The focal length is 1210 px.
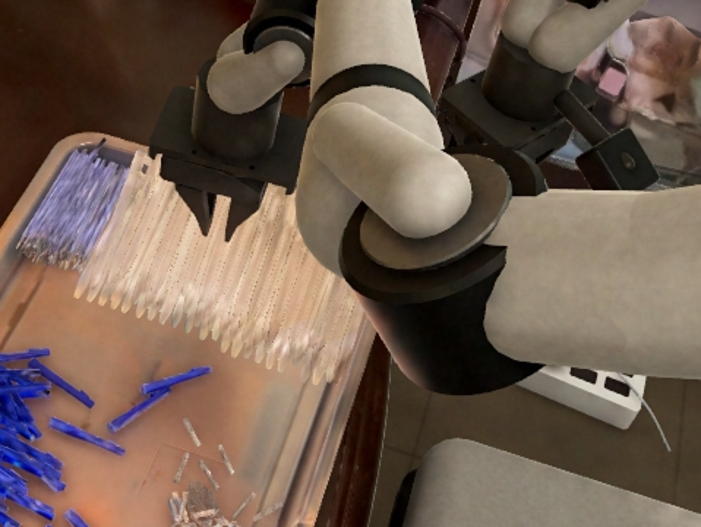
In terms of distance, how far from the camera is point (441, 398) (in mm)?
1425

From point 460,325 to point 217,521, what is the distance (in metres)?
0.399

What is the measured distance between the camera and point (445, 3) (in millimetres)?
1268

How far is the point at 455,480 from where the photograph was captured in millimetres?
1109

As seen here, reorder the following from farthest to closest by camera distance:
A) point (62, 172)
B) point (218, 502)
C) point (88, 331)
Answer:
1. point (62, 172)
2. point (88, 331)
3. point (218, 502)

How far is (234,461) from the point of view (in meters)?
0.844

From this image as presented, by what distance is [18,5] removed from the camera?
3.712ft

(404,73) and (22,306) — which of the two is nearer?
(404,73)

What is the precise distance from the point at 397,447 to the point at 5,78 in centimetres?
59.8

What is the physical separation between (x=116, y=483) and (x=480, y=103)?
35.7cm

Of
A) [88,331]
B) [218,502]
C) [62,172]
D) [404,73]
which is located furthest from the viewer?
[62,172]

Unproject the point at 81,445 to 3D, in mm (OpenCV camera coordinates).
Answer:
(-186, 126, 829)

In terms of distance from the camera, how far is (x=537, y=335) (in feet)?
1.457

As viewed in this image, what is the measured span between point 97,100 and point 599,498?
58.5 centimetres

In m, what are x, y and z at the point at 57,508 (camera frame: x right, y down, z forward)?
(-0.194, 0.162, 0.794)

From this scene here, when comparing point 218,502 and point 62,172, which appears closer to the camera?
point 218,502

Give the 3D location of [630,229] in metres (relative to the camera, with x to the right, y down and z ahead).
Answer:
(0.097, -0.012, 0.421)

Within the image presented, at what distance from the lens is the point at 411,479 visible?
1209 millimetres

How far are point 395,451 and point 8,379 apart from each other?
2.014 feet

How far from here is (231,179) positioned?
815 mm

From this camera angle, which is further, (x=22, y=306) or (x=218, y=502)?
(x=22, y=306)

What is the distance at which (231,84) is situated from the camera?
75.3 centimetres

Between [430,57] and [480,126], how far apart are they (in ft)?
1.355
